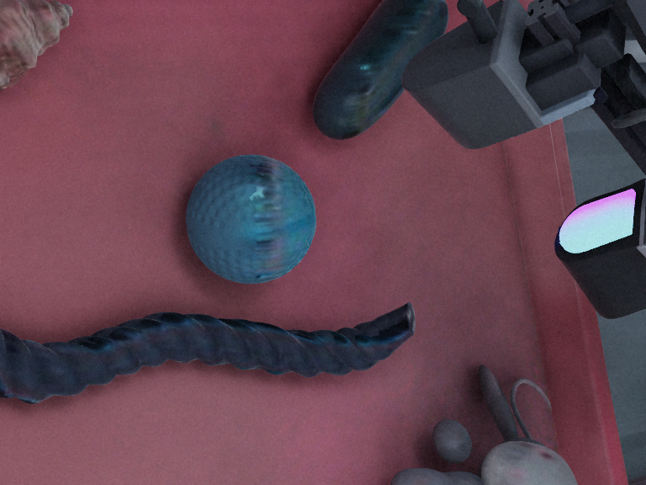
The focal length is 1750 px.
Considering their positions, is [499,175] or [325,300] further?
[499,175]

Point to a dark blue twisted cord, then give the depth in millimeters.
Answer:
(116,347), 527 millimeters

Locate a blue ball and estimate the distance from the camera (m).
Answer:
[244, 226], 0.537 m

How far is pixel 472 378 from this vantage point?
632mm

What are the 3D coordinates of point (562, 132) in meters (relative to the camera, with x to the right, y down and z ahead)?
(0.090, -0.041, 0.656)

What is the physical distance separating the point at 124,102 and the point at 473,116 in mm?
134

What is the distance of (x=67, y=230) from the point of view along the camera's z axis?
1.768 ft

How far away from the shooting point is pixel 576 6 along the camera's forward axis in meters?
0.458

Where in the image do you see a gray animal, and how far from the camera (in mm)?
[535, 459], 592 mm

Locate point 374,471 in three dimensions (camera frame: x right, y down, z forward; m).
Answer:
(0.018, 0.079, 0.599)

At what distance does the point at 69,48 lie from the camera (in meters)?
0.548

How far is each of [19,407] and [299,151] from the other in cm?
13.8

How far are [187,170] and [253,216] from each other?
0.042 meters

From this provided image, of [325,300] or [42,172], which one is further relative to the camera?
[325,300]

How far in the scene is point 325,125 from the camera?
587 mm

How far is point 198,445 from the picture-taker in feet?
1.830

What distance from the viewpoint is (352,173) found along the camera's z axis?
61.1 centimetres

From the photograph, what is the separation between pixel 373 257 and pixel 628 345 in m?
0.210

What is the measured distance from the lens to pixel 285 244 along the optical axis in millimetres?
542

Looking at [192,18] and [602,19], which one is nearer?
[602,19]
